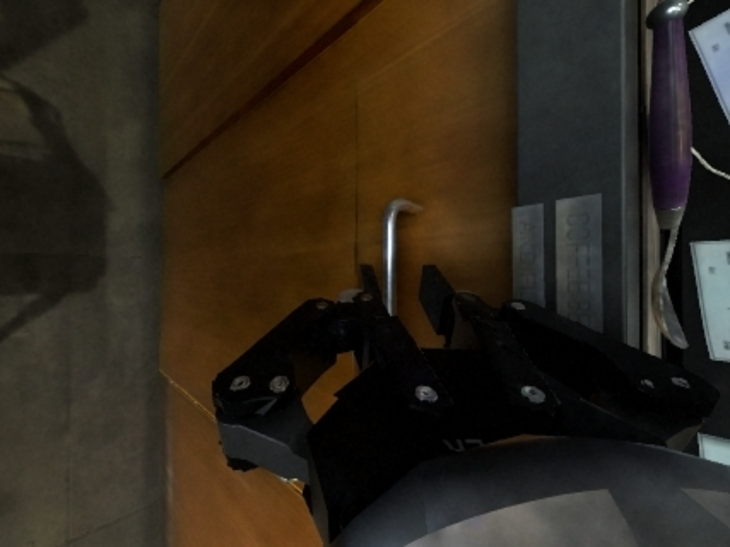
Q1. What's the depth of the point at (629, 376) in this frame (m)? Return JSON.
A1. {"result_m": 0.092}

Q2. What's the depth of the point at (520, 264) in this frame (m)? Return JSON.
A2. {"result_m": 0.149}

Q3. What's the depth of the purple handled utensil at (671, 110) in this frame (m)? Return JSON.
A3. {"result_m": 0.145}

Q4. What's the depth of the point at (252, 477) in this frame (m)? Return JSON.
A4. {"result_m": 0.352}

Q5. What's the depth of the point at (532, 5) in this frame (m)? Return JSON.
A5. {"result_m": 0.148}

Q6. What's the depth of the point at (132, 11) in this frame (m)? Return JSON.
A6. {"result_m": 0.686}

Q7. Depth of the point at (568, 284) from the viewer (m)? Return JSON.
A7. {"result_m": 0.137}

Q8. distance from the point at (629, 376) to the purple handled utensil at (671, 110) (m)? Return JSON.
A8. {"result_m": 0.125}

